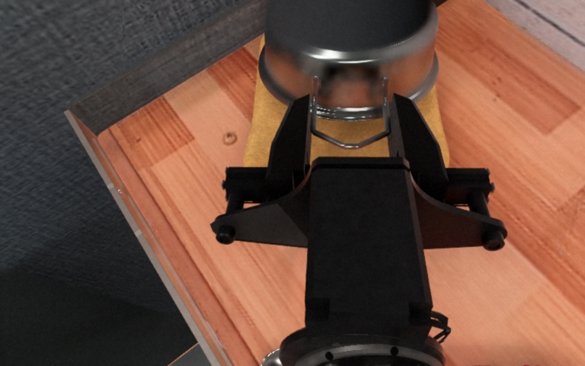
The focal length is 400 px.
<question>Estimate depth: the surface at (x=141, y=287). Round it.</question>
<answer>0.48 m</answer>
<question>Estimate depth: the surface at (x=347, y=313). Round it.</question>
<answer>0.09 m</answer>
<question>Estimate depth: the surface at (x=114, y=14). Round it.</question>
<answer>0.21 m</answer>
<question>Estimate depth: the surface at (x=408, y=107). Round it.</question>
<answer>0.17 m</answer>
<question>Estimate depth: the surface at (x=393, y=59). Round it.</question>
<answer>0.18 m</answer>
<question>Estimate depth: the surface at (x=20, y=326). Round it.</question>
<answer>0.38 m</answer>
